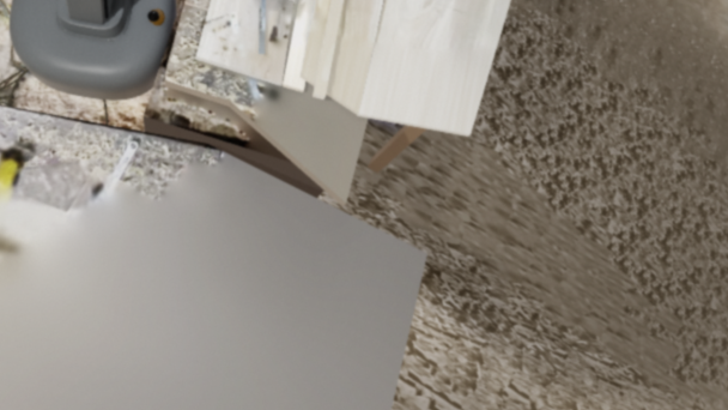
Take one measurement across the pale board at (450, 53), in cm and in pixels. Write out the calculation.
Real span ≈ 39.1 cm
Edges: (376, 36), (491, 63)
Span in pixels = √((491 - 376)² + (63 - 36)²) = 118 px
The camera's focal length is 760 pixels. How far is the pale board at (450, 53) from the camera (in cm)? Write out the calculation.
Depth = focal length · real span / span in pixels = 760 · 39.1 / 118 = 251.8 cm
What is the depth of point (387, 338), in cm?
234.3
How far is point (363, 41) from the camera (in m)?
2.378
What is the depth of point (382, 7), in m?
2.431
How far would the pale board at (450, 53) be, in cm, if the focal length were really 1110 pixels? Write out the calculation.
Depth = focal length · real span / span in pixels = 1110 · 39.1 / 118 = 367.8 cm
